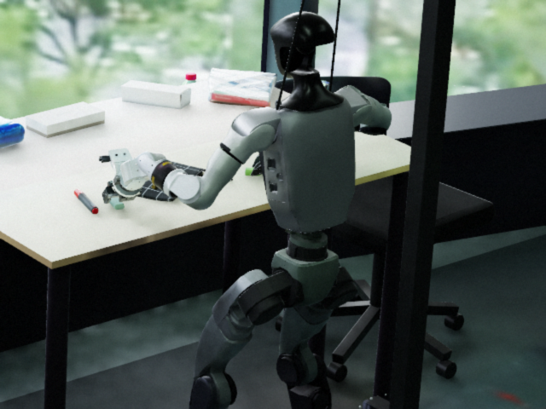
Input: Guess how far the flat white box at [42, 124] is from the lens. I need it in m.
Output: 4.66
Input: What's the difference between how far the surface at [163, 383] is and how far the surface at [233, 326] is from the camera, in m?
Output: 0.95
Input: Where along the depth axis is the long white box at [175, 101], counting from the camera, in m?
Output: 4.90
Input: The surface at [429, 387] is how far from the camera, in m?
Output: 5.20
Input: I want to know how far the surface at [507, 158] is from the camera. I need it in m.
Output: 6.14
Input: what is distance of the surface at [112, 214] to the camera
I need it in m.
Output: 4.23
